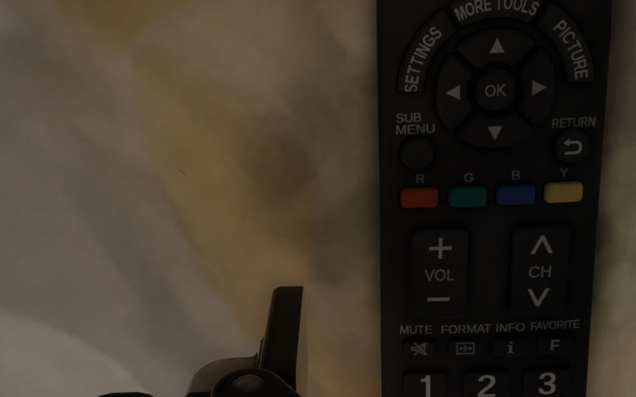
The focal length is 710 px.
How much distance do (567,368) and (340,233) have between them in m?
0.06

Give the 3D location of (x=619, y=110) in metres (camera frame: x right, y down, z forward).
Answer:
(0.072, -0.021, 0.170)

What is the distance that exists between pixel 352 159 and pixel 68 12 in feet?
0.26

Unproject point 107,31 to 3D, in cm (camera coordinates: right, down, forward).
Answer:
(-5.1, -4.0, 17.2)

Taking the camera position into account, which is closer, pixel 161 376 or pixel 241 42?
pixel 241 42

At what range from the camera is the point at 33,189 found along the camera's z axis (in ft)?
0.60

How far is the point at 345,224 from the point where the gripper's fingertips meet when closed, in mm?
36

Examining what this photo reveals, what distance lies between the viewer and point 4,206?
7.23 inches

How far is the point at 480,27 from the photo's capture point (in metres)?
0.15

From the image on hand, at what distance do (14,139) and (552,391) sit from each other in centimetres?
14.6

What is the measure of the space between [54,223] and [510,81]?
0.390ft

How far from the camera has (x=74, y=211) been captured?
18.5 centimetres

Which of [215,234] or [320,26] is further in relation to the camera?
[215,234]

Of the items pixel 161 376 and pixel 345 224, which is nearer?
pixel 345 224

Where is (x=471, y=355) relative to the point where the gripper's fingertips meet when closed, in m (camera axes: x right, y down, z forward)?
(0.001, 0.012, -0.001)

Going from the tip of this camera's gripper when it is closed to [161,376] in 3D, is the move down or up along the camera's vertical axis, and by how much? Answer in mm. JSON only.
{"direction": "down", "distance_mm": 26}

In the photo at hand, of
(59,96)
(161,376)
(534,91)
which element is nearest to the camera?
(534,91)

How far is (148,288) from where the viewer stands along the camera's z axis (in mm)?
194

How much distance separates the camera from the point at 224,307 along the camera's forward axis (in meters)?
0.20

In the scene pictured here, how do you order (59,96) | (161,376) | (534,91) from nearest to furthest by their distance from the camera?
(534,91) < (59,96) < (161,376)

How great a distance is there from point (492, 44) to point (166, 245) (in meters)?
0.10

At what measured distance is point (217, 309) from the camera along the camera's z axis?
19.6cm

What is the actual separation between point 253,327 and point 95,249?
0.155 feet

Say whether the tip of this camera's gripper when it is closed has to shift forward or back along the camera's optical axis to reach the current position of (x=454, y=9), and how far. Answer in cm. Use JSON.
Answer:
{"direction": "back", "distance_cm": 2.2}

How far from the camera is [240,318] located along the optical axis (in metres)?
0.20

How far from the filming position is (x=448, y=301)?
16.3 centimetres

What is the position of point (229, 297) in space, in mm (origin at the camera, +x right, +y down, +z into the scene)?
(-24, 27, 195)
